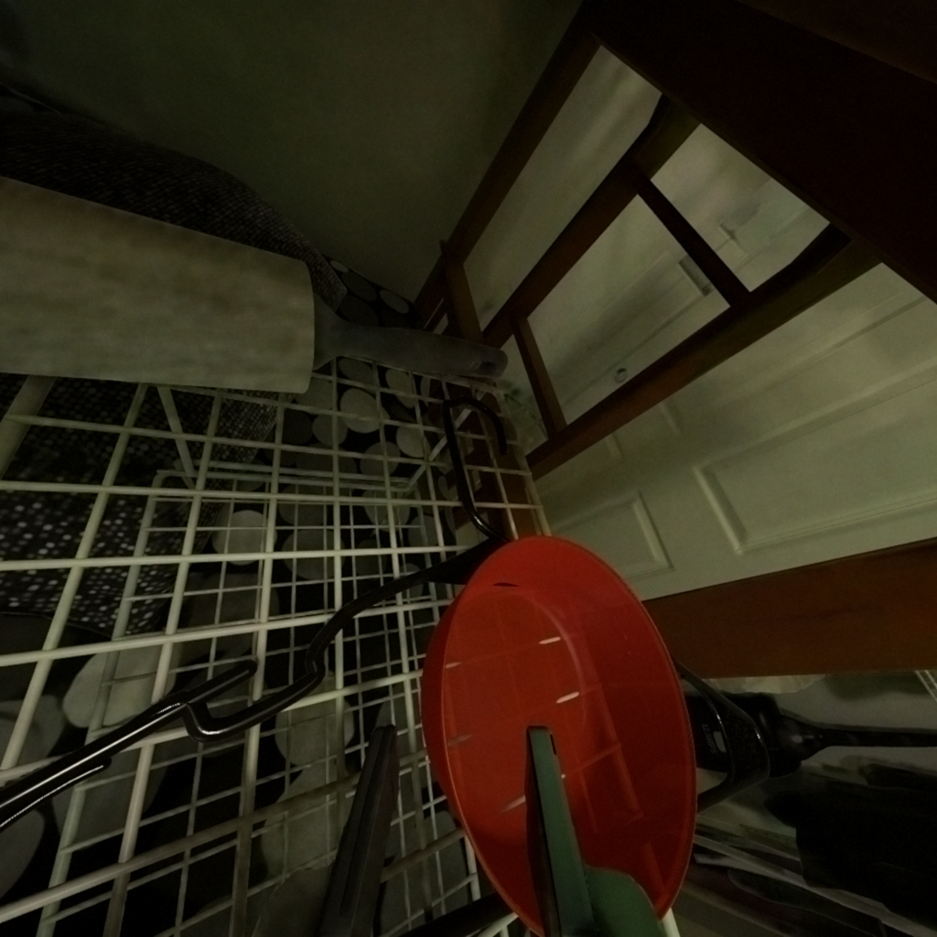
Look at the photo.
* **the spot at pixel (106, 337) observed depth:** 11 cm.
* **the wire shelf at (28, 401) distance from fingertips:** 20 cm.
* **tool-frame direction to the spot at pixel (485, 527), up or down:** Up.
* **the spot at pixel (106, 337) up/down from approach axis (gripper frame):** Up 12 cm.
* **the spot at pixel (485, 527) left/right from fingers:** Right 1 cm.
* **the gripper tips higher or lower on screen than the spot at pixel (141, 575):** Lower.
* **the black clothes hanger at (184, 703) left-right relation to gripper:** Left.
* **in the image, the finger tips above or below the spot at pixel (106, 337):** Below.
